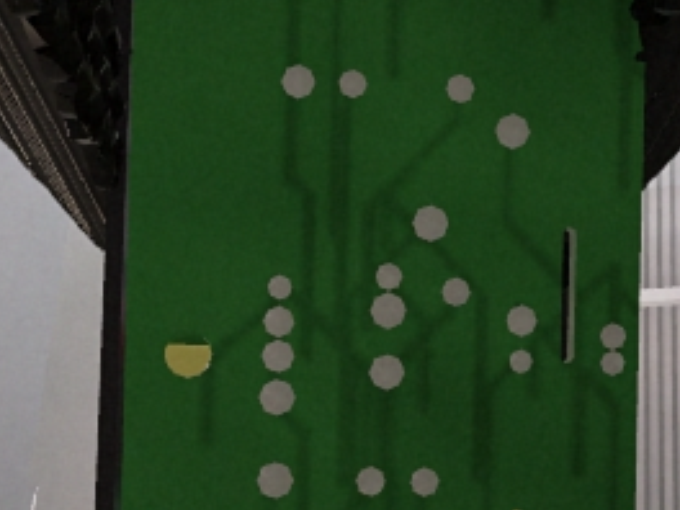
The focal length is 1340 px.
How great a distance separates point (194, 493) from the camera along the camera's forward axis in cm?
9.0

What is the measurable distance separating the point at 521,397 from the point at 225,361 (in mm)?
21

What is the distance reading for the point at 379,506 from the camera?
0.300 ft

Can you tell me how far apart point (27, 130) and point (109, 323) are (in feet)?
0.059

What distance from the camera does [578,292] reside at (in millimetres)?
94

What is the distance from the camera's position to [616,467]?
0.094 meters

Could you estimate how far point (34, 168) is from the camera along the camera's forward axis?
0.370 feet

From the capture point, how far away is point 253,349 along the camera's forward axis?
0.091 metres

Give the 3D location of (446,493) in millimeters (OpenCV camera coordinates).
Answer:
(7, 16, 92)

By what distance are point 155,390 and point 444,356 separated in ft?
0.065

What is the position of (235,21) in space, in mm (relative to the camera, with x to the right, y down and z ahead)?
(-7, -16, 92)

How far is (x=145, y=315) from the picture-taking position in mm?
90

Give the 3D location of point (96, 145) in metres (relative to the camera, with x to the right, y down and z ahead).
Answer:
(-0.020, -0.009, 0.108)

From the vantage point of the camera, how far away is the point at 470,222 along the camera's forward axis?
0.306 ft

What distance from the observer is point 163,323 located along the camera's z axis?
0.090 metres

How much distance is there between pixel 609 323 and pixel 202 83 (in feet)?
0.107

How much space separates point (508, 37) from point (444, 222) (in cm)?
1.4
